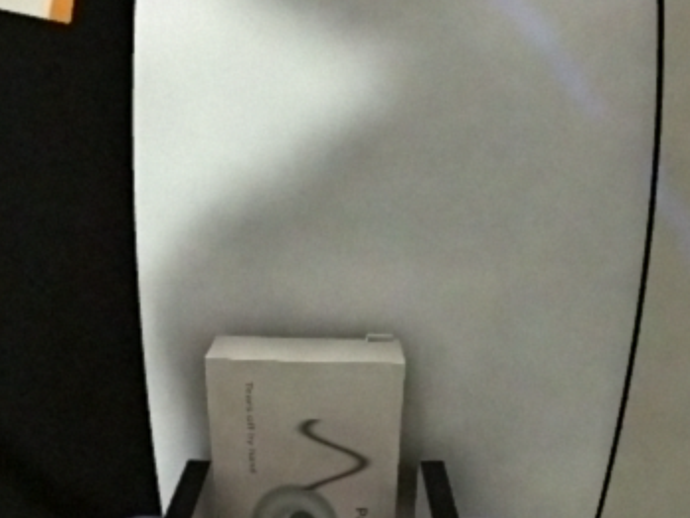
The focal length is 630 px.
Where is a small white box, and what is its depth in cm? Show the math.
Pixel: (321, 428)
Edge pixels: (215, 481), (397, 481)
Size in the image = 397 − 215 = 182 px
Actual size ≈ 4.8 cm
Distance from the camera = focal length × actual size / size in the image = 630 × 4.8 / 182 = 16.6 cm
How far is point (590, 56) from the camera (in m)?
0.15
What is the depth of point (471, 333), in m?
0.16
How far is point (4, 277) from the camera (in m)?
0.18
